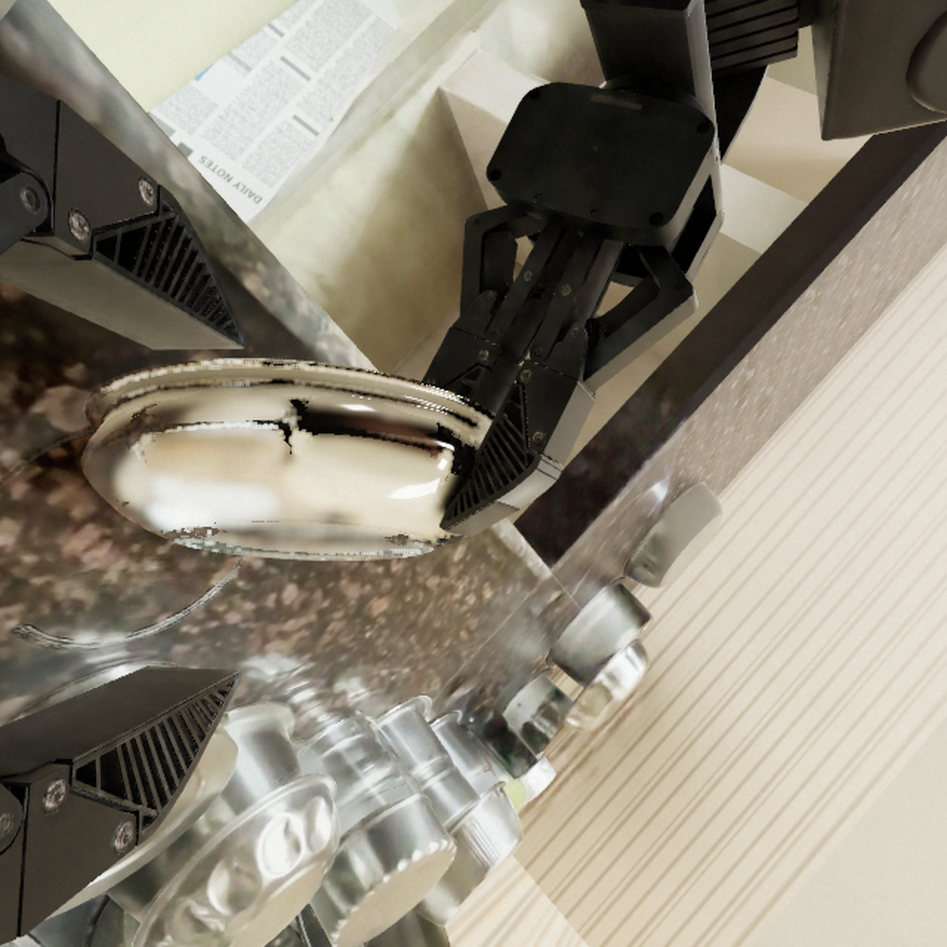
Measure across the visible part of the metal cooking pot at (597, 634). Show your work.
True size ≈ 21.4 cm
Edges: (558, 667), (639, 600)
Size in the image = √((639 - 558)² + (667 - 600)²) = 105 px
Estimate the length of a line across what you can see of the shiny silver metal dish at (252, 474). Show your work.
True size ≈ 13.9 cm
Edges: (86, 445), (471, 471)
Size in the image = √((471 - 86)² + (471 - 445)²) = 386 px
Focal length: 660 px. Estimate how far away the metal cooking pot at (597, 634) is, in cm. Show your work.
Distance = focal length · true size / size in the image = 660 · 21.4 / 105 = 134.5 cm
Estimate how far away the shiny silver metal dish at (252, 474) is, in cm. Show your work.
Distance = focal length · true size / size in the image = 660 · 13.9 / 386 = 23.8 cm
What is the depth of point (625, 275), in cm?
27.1
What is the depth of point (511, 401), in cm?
25.0
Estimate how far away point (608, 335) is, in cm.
24.9
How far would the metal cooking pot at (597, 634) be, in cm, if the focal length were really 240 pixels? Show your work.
Distance = focal length · true size / size in the image = 240 · 21.4 / 105 = 48.9 cm
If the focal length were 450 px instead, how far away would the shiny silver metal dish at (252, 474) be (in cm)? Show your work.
Distance = focal length · true size / size in the image = 450 · 13.9 / 386 = 16.2 cm
